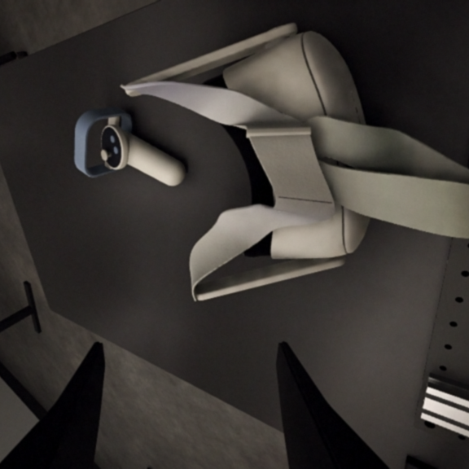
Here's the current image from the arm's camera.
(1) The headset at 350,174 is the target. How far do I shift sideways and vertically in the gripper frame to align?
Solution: 10.7 centimetres right, then 4.3 centimetres up
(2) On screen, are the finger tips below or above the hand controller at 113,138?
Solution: below
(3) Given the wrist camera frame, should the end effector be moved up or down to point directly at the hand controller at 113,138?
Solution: up
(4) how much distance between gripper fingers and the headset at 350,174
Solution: about 16.7 centimetres
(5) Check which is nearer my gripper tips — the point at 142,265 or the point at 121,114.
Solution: the point at 121,114
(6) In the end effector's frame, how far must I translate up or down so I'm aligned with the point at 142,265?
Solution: 16.8 centimetres down
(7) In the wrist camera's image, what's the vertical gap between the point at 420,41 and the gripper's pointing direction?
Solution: 12.8 centimetres up
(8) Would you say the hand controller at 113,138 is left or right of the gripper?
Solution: left
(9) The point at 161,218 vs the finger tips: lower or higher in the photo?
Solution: higher
